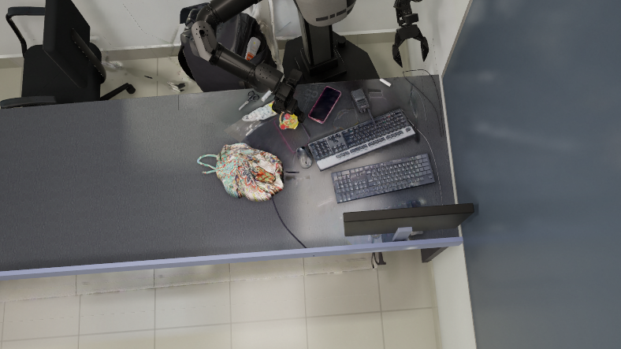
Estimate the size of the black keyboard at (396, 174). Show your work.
True span ≈ 44.1 cm
Endpoints: (334, 188), (430, 167)
Apparent span = sqrt((430 - 334)^2 + (188 - 167)^2) = 98 px
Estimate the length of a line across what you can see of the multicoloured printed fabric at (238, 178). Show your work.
True span ≈ 23.7 cm
Endpoints: (232, 196), (251, 147)
Apparent span = sqrt((251 - 232)^2 + (196 - 147)^2) = 53 px
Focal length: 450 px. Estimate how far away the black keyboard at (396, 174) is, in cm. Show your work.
Distance = focal length * true span / apparent span = 450 * 44.1 / 98 = 202.5 cm
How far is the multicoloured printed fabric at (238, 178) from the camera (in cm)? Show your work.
Distance = focal length * true span / apparent span = 450 * 23.7 / 53 = 201.2 cm
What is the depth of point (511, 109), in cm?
125.0
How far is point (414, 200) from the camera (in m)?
2.012
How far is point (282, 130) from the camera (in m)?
2.077
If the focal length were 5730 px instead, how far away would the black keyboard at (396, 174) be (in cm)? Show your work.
Distance = focal length * true span / apparent span = 5730 * 44.1 / 98 = 2578.5 cm
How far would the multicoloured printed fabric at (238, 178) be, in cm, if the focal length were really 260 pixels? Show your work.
Distance = focal length * true span / apparent span = 260 * 23.7 / 53 = 116.3 cm
